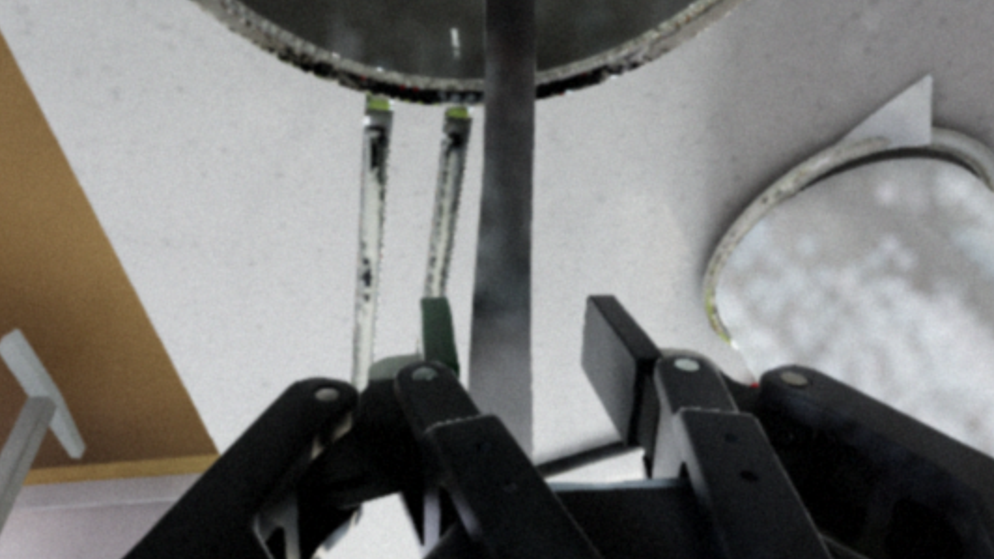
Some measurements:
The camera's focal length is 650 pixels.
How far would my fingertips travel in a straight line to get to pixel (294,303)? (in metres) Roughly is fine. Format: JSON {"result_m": 0.20}
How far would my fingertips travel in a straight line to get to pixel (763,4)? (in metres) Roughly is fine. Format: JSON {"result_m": 0.18}
